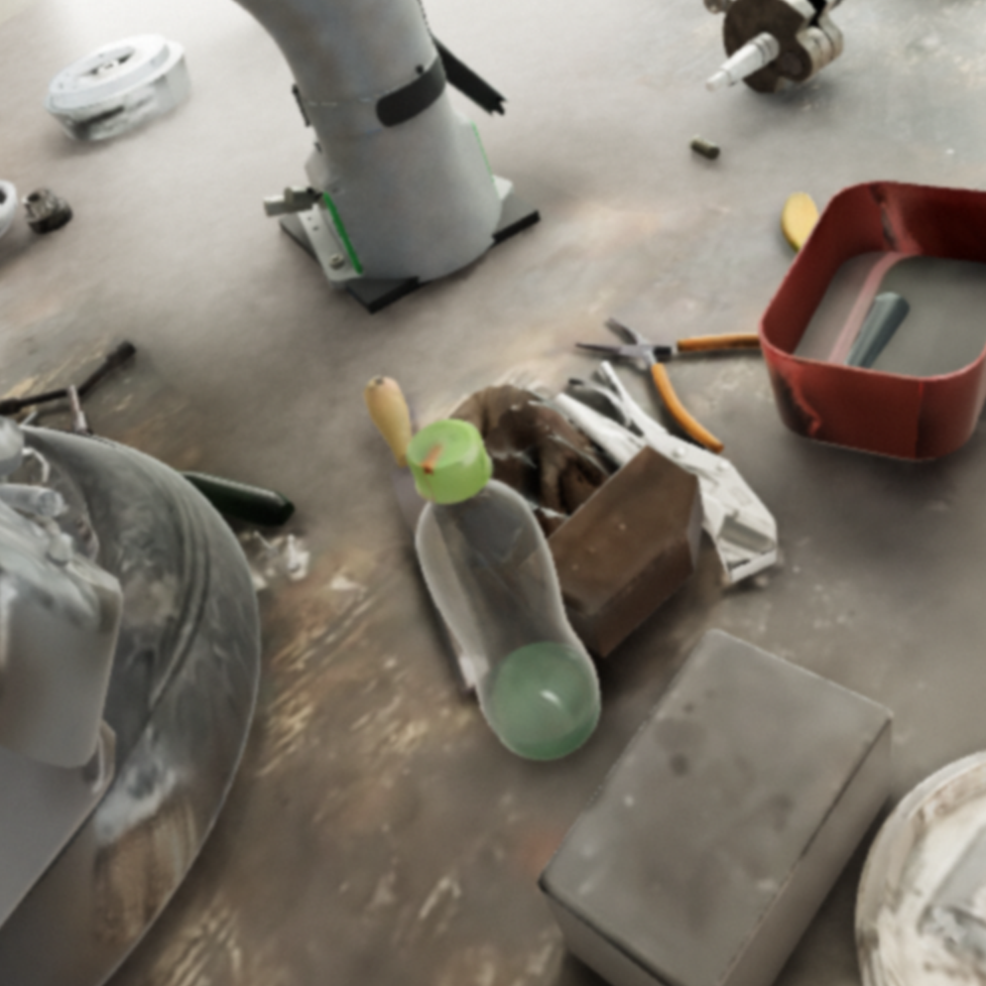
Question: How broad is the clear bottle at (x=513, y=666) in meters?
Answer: 0.049 metres

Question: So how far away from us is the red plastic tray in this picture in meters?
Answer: 0.677 metres

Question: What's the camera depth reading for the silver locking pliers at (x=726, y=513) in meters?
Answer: 0.591 metres

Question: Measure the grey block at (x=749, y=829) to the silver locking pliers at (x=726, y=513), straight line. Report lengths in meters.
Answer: 0.215 metres

